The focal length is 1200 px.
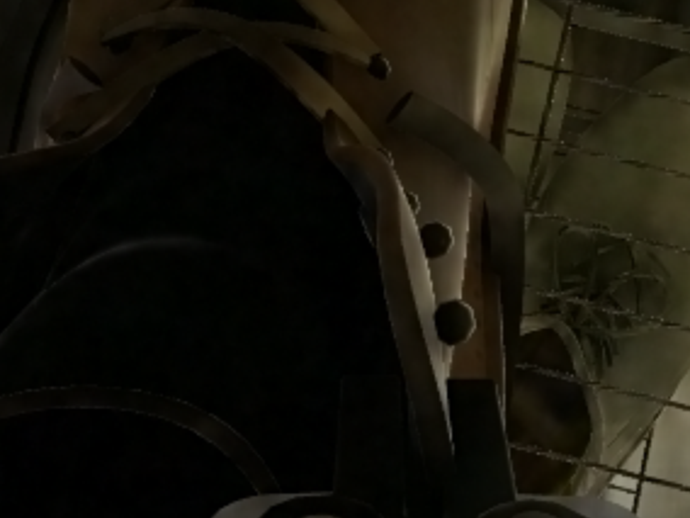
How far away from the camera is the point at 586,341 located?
20.53 inches

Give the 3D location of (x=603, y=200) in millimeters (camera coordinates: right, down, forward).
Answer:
(124, -28, 570)

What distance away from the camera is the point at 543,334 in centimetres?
58.6

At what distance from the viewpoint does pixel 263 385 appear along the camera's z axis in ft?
0.504

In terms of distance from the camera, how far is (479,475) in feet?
0.400

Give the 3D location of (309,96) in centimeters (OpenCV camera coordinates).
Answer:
(-0.6, -2.6, 19.2)

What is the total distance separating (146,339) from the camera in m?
0.152

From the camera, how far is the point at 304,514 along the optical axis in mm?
108

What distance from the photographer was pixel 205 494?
0.832 feet

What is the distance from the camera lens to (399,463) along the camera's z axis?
124 millimetres

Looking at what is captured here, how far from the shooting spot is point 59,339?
152 millimetres

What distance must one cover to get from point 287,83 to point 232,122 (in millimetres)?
12

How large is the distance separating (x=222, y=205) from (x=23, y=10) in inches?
9.88

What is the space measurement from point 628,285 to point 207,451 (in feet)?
1.116

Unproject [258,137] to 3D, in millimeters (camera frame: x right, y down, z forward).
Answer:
(-14, -20, 195)

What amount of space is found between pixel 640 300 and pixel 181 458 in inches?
13.60
